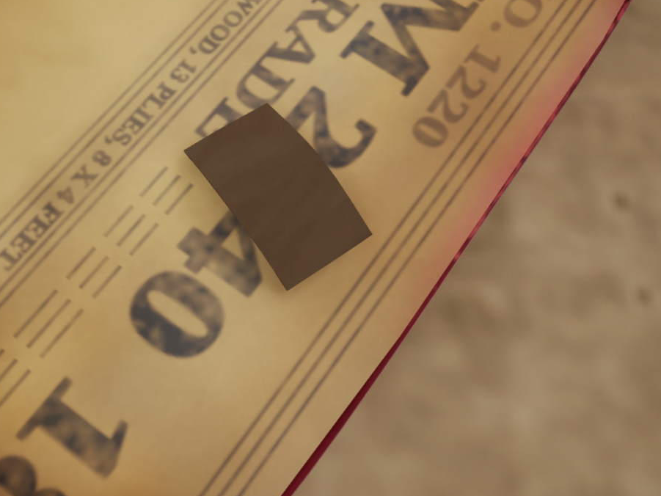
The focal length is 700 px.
camera-to-surface at (284, 154) distance	26 centimeters.
straight-line distance the surface at (82, 133) to the surface at (356, 210)	11 centimeters.
the surface at (207, 411) z-depth	23 centimeters.
distance camera to the surface at (82, 133)	27 centimeters.
the surface at (98, 205) depth (from camera)	26 centimeters.
the surface at (361, 327) camera depth	25 centimeters.
sensor-to-surface at (356, 210) distance	26 centimeters.
